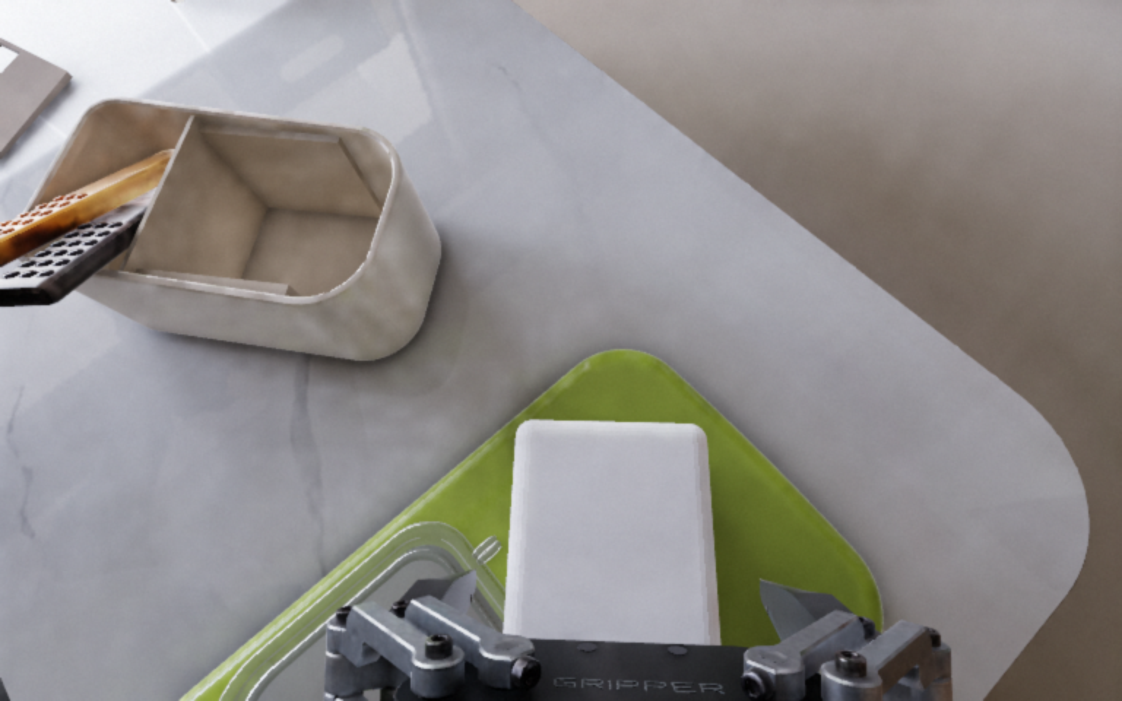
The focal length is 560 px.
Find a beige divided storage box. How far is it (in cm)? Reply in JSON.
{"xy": [344, 249], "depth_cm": 42.3}
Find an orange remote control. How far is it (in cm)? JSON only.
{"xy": [117, 187], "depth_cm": 34.5}
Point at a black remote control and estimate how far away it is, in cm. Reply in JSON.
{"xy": [70, 251], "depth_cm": 29.9}
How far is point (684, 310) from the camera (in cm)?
39.4
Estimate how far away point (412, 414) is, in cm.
38.0
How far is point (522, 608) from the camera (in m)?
0.231
